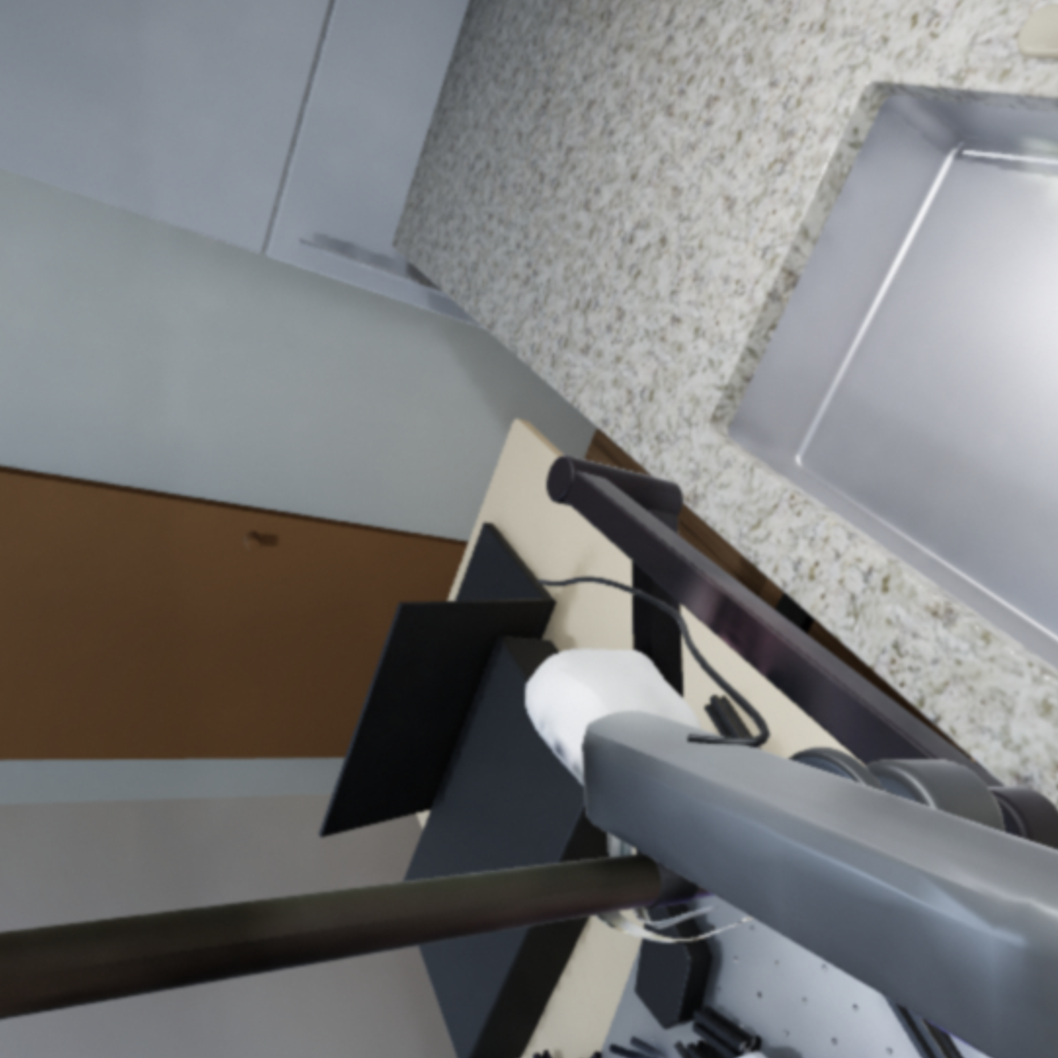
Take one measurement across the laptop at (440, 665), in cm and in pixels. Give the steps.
Real size ~ 46.6 cm
Endpoints: (330, 835), (515, 552)
Size in pixels = sqrt((515 - 330)**2 + (835 - 552)**2) = 338 px
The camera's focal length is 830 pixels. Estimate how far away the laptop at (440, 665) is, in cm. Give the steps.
Distance = focal length * real size / size in pixels = 830 * 46.6 / 338 = 114.4 cm
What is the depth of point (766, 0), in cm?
95.4
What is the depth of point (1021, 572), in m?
0.778
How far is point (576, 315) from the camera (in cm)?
118.9
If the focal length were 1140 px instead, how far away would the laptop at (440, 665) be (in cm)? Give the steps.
Distance = focal length * real size / size in pixels = 1140 * 46.6 / 338 = 157.2 cm
